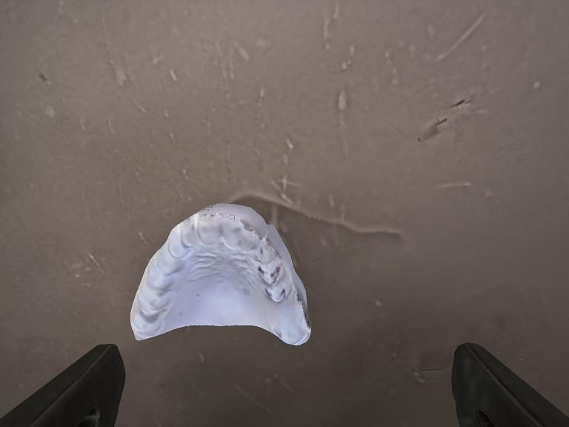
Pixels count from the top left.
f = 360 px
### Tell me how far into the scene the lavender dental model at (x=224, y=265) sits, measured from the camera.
14.7 centimeters

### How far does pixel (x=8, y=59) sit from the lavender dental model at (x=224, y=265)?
12.2 centimeters

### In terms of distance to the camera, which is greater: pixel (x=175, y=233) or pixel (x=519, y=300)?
Pixel (x=519, y=300)

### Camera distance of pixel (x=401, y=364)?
16.8 centimeters

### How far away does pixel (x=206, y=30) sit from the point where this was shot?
14.2 centimeters

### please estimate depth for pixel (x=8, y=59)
14.7 centimeters

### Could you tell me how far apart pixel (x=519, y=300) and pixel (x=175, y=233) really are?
15.1 centimeters

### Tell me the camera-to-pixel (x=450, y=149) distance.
14.8 centimeters

